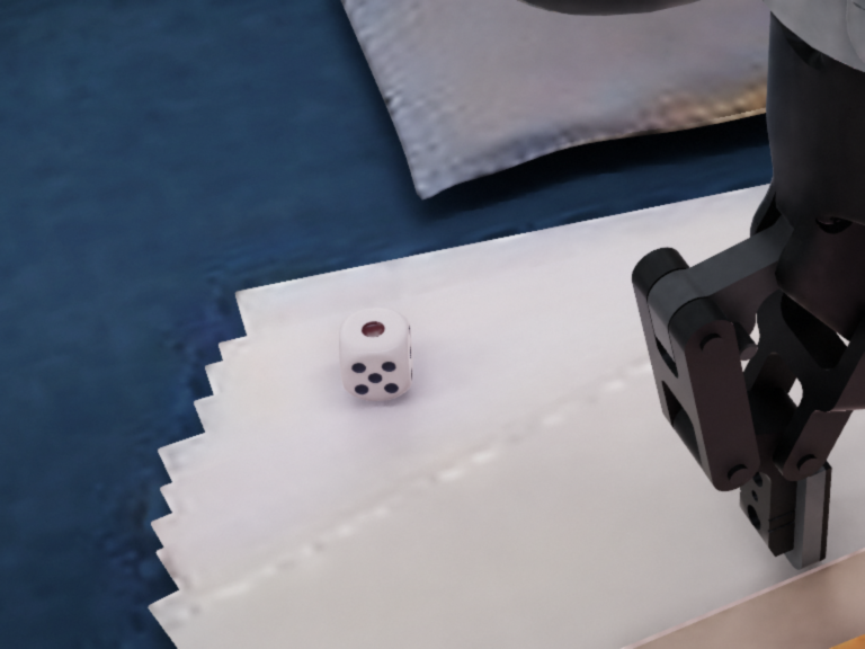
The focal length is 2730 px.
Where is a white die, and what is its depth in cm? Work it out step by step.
Pixel: (386, 365)
Edge pixels: (376, 307), (376, 400)
Apparent size = 400 - 307 = 93 px
True size ≈ 2.4 cm
Distance = focal length × true size / apparent size = 2730 × 2.4 / 93 = 70.5 cm
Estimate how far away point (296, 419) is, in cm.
70.8
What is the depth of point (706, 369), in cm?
57.8
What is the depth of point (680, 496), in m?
0.676
